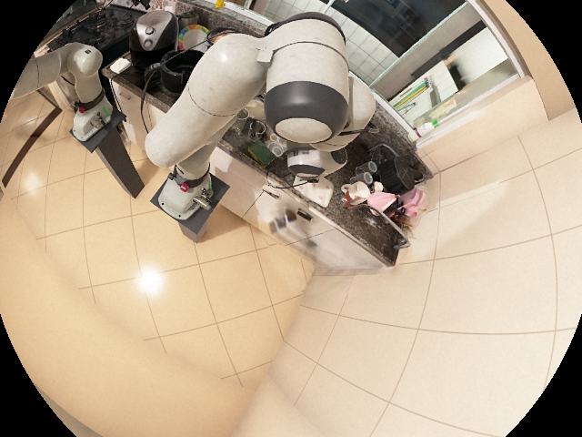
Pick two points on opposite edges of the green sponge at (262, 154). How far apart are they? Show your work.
Physical size ≈ 10.9 cm
Edges: (252, 144), (270, 162)
Size in the image = √((270 - 252)² + (162 - 144)²) = 25 px
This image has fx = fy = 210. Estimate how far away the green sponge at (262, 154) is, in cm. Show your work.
Depth = focal length · physical size / size in the image = 210 · 10.9 / 25 = 91.6 cm
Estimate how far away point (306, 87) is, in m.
0.188
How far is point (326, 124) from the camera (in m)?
0.212
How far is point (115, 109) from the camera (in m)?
0.644
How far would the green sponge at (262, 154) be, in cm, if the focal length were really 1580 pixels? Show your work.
Depth = focal length · physical size / size in the image = 1580 · 10.9 / 25 = 688.9 cm
